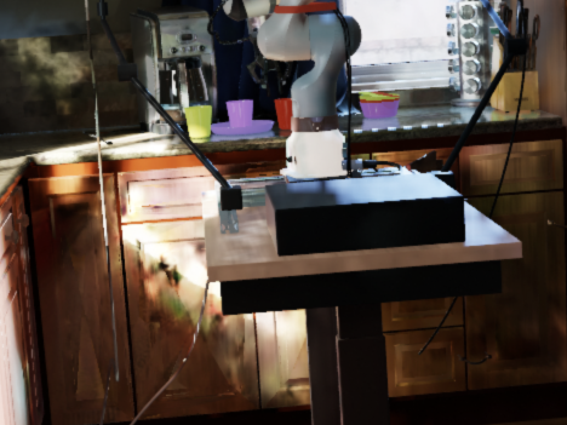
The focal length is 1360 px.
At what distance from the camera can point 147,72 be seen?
3.977m

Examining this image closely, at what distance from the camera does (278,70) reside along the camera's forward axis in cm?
382.9

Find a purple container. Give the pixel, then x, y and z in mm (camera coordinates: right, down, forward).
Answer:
(387,112), at (305, -296, 4008)

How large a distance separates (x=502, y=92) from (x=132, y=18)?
1109 millimetres

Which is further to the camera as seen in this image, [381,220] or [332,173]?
[332,173]

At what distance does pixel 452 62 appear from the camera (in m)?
4.249

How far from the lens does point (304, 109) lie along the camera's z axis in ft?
10.960

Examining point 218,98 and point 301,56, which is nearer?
point 301,56

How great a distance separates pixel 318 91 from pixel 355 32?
0.171 m

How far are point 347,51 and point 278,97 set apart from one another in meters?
0.914

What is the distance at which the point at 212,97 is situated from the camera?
13.194 feet

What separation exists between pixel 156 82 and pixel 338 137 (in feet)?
2.619

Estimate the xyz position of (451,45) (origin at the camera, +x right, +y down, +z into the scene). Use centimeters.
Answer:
(52.3, -52.1, 423.9)

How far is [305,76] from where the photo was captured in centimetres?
335.0

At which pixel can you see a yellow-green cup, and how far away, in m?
(202,118), 3.770 m

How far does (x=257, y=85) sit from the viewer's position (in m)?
4.193

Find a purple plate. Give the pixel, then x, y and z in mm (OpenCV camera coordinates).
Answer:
[262,127], at (-59, -238, 3818)

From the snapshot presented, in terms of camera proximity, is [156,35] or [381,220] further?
[156,35]

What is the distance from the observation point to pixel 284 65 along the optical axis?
420.0cm

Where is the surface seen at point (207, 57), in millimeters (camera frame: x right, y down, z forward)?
(-223, -457, 4013)
